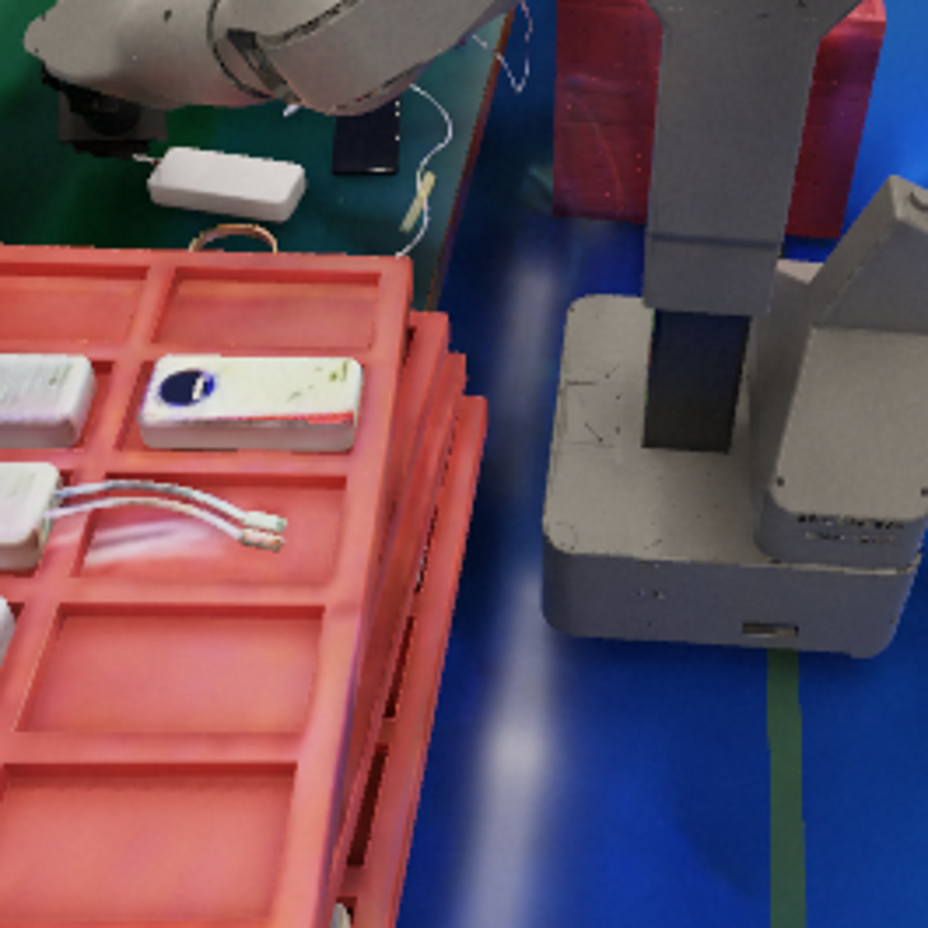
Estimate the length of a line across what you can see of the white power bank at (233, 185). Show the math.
True size ≈ 15.9 cm
Edge pixels: (150, 173), (300, 195)
Apparent size = √((300 − 150)² + (195 − 173)²) = 152 px
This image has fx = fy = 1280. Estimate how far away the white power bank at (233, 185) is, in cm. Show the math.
Depth = focal length × true size / apparent size = 1280 × 15.9 / 152 = 133.9 cm
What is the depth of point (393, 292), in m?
1.031
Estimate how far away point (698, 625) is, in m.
1.741
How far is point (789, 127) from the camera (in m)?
1.371
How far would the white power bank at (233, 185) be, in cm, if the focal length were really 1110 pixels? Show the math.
Depth = focal length × true size / apparent size = 1110 × 15.9 / 152 = 116.1 cm
